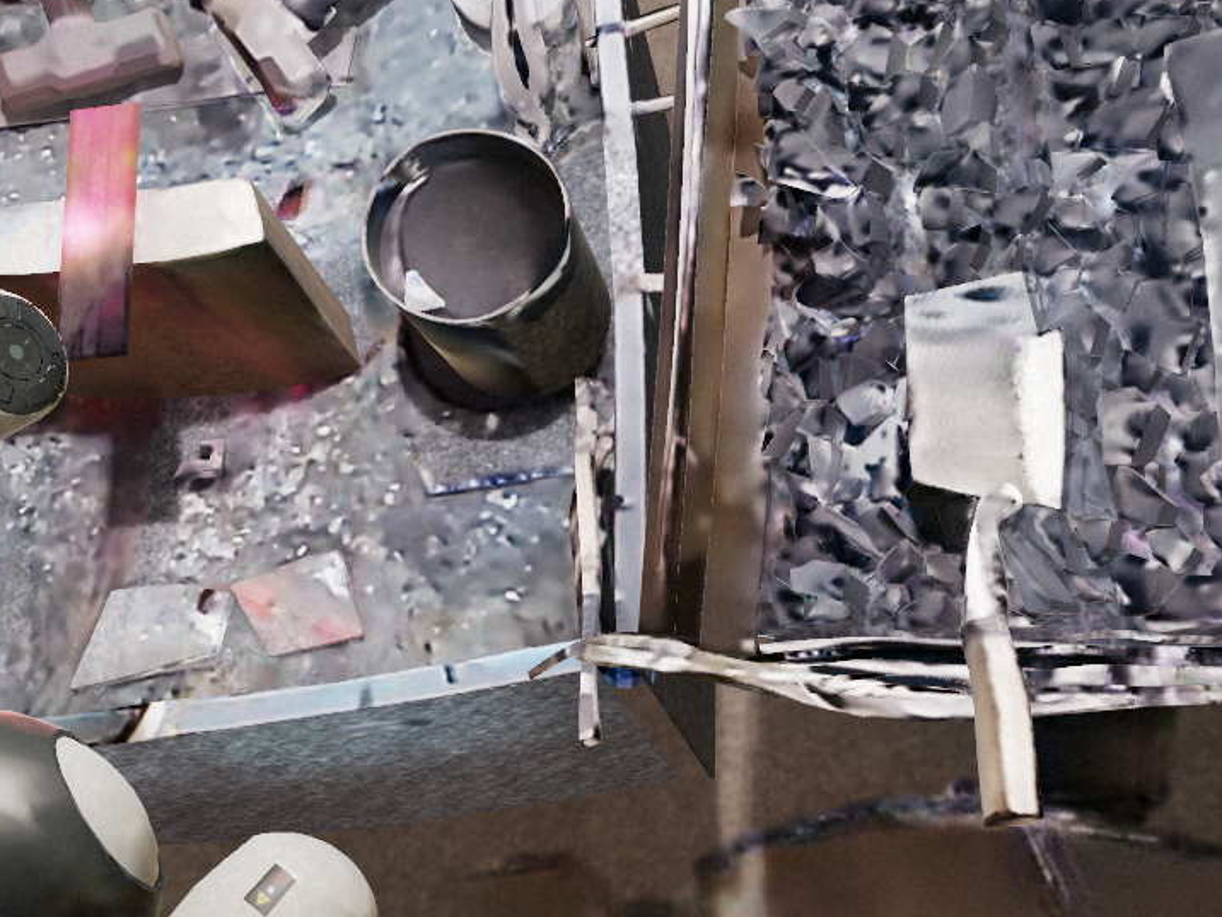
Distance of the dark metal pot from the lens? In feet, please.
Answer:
4.5 ft
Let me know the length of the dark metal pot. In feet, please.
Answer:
0.9 ft
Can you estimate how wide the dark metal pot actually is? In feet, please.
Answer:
0.6 ft
